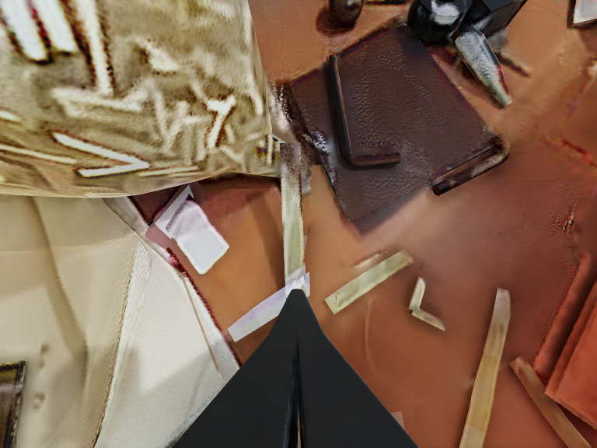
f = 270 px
What distance is the small hex key near (499, 138) from the camera at in centimetres? A rough figure will do. 14
What's the depth of point (184, 309) in this frame in centimetres? A rough figure will do. 13
Estimate how far from the lens the long yellowish strip near (484, 392) is. Give it in centimetres. A rough figure will do. 12
Assess if the pale yellow strips near (287, 166) is at a larger distance from the camera than the dark hex key near (344, 135). No.
Distance of point (161, 407) relative to the long yellowish strip near (484, 392) in centimetres? A rough figure will do. 14
How far away does the small white paper scrap near (209, 241) sit from the point where this was shot in centimetres? A rough figure will do. 14
